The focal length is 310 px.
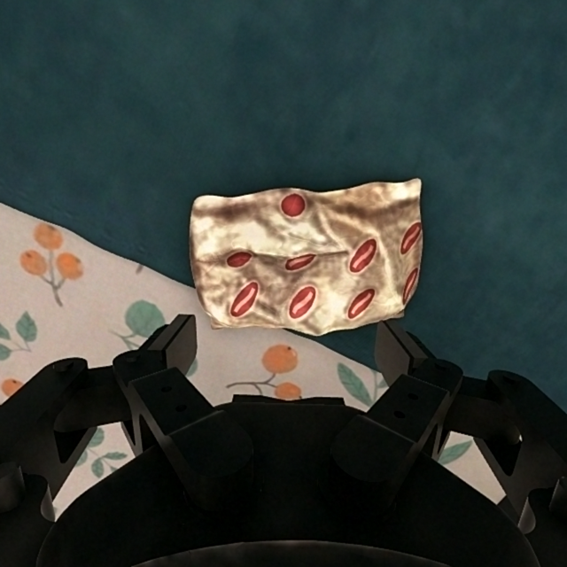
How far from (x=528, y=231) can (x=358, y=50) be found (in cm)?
16.6

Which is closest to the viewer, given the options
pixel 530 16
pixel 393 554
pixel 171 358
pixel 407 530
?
pixel 393 554

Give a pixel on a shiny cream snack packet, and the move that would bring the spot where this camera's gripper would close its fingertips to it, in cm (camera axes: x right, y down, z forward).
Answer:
(337, 284), offset (3.4, -2.2, 4.7)

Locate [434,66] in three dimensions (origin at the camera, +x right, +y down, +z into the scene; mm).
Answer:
(92, -131, 188)

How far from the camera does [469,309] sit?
0.23 metres

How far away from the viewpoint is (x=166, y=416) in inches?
2.68

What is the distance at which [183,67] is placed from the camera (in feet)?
0.63

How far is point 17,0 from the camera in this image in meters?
0.18

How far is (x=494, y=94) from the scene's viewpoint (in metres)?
0.19

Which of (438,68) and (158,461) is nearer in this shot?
(158,461)

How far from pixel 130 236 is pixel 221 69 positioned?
4.93 inches

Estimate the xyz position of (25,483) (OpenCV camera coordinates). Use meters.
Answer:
(-0.054, 0.042, 0.065)

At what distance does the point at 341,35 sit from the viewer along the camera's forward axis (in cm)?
18.4

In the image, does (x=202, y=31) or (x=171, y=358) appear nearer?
(x=171, y=358)

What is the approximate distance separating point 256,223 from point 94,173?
11.9cm

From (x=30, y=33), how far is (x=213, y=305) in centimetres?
19.8

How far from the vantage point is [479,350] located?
0.24m

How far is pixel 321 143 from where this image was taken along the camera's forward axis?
20.2cm
